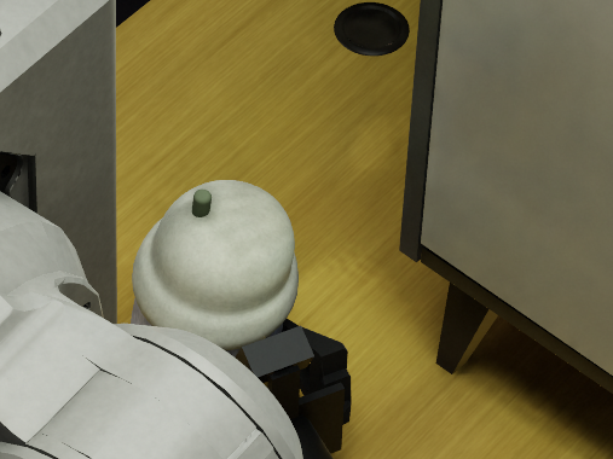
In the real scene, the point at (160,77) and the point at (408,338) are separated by thirty-one centimetres, point to point.
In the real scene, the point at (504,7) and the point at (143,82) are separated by fifty-five centimetres, point to point.
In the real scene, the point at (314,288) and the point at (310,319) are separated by three centimetres, point to point.
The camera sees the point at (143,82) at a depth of two hundred fifty-seven centimetres.
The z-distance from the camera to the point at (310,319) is two hundred forty-two centimetres.
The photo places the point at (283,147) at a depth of two hundred fifty-three centimetres.
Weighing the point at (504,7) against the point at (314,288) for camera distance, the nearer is the point at (504,7).
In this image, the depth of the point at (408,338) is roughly two hundred forty-one centimetres.
